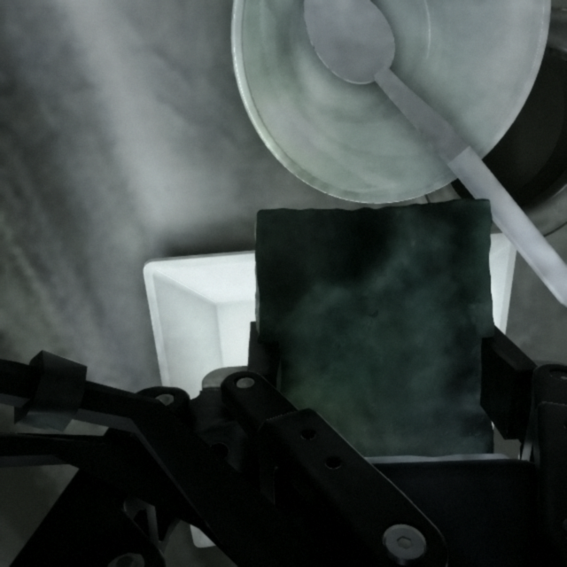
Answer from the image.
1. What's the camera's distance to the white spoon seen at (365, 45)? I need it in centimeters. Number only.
21.1
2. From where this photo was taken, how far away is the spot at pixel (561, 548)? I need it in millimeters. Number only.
69
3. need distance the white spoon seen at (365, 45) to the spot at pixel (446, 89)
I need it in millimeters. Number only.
42
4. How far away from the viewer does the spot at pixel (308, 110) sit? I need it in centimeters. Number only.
22.4
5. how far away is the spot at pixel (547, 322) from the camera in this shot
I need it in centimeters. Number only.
31.4
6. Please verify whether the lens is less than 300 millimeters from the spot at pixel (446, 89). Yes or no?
Yes
